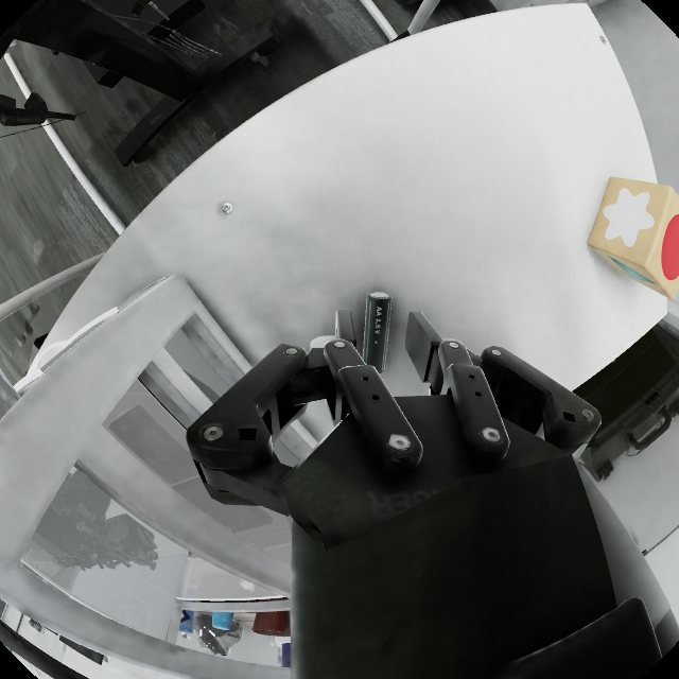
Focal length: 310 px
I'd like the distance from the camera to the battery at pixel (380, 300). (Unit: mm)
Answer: 166 mm
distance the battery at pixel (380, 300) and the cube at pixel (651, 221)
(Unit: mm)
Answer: 178 mm
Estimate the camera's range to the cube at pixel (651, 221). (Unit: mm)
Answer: 108 mm
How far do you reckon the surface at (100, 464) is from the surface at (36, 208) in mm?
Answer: 1533 mm
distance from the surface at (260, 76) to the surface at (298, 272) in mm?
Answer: 969 mm
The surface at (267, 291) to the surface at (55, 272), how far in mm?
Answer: 1434 mm
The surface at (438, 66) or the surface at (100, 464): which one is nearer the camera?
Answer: The surface at (100, 464)
